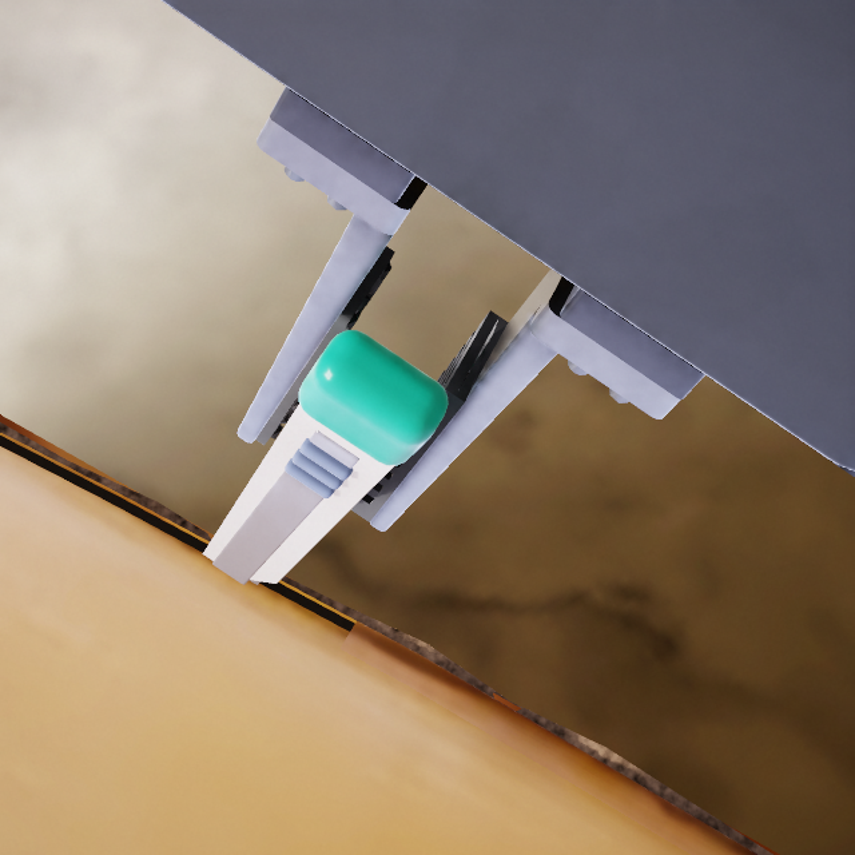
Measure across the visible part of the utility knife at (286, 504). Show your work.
True size ≈ 1.8 cm
Edge pixels: (249, 480), (328, 531)
Apparent size = √((328 - 249)² + (531 - 480)²) = 94 px
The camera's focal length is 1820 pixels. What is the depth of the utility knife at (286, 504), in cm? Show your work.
Distance = focal length · true size / apparent size = 1820 · 1.8 / 94 = 34.9 cm
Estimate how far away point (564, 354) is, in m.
0.29
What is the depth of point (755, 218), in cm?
25.5
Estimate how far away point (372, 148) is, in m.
0.28
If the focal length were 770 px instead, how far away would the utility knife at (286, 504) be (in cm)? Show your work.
Distance = focal length · true size / apparent size = 770 · 1.8 / 94 = 14.7 cm
